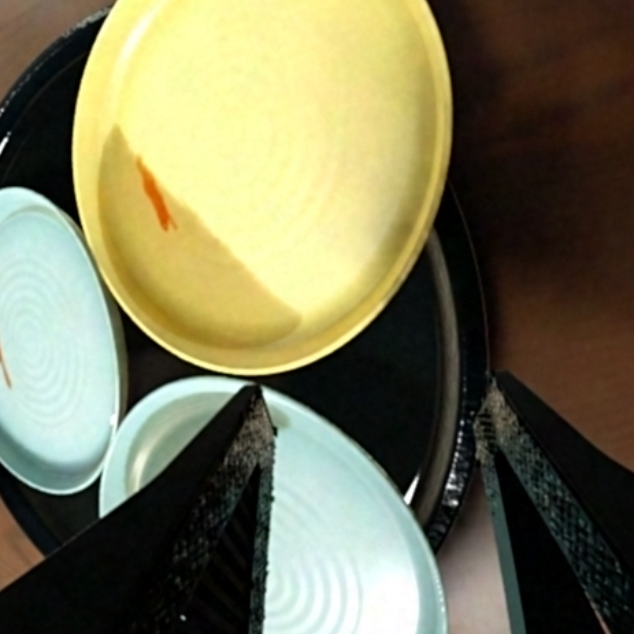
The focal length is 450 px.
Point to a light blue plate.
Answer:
[13,367]

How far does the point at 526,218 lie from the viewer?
0.15 meters

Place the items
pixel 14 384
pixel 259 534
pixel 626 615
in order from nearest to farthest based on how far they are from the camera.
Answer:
pixel 626 615
pixel 259 534
pixel 14 384

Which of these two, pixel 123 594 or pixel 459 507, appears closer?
pixel 123 594

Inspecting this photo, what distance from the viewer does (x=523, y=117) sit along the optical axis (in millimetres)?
147

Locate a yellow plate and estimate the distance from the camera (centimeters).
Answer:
(256,112), 15.7 centimeters

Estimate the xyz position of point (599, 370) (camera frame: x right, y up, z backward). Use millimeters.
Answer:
(106, -23, -148)

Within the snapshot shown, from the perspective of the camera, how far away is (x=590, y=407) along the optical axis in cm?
15.0

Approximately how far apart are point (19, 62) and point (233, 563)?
358 millimetres

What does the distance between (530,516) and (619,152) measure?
0.14 metres

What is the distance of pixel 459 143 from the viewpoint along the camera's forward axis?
157 millimetres

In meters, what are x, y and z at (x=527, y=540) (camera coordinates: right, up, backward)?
(0.037, -0.042, -0.070)

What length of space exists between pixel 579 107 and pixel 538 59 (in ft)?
0.08

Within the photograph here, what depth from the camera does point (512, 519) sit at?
0.238 feet

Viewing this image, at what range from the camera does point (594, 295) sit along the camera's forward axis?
0.15 m

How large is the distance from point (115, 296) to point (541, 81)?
208mm

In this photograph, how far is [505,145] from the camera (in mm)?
151

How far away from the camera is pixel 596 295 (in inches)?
5.72

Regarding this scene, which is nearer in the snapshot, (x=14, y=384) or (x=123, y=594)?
(x=123, y=594)
